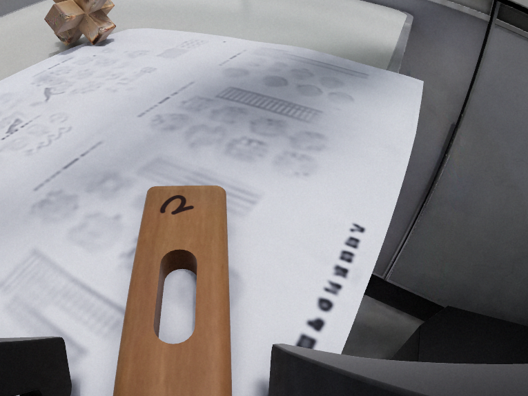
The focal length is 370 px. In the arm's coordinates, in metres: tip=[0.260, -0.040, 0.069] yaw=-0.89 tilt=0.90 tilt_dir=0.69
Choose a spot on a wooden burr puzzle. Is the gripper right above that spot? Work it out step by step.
Wooden burr puzzle: pixel (69, 14)
Spot straight below the gripper: (168, 379)
Gap right in the image ≈ -0.108 m
Gap up in the image ≈ 0.262 m
Image right, in the arm's axes = (cos(yaw), sin(yaw)) = (cos(-0.89), sin(-0.89)) = (0.629, -0.777)
Image up, in the arm's axes = (-sin(yaw), cos(yaw)) = (0.777, 0.629)
Move = gap right × image right + gap up × image up = -0.108 × (0.629, -0.777) + 0.262 × (0.777, 0.629) = (0.136, 0.249) m
Target = tip + move = (0.260, -0.040) + (0.136, 0.249) = (0.396, 0.209) m
Distance to move = √(0.136² + 0.249²) = 0.284 m
Lined up (within 0.02 m)? 0.284 ≥ 0.02, so no
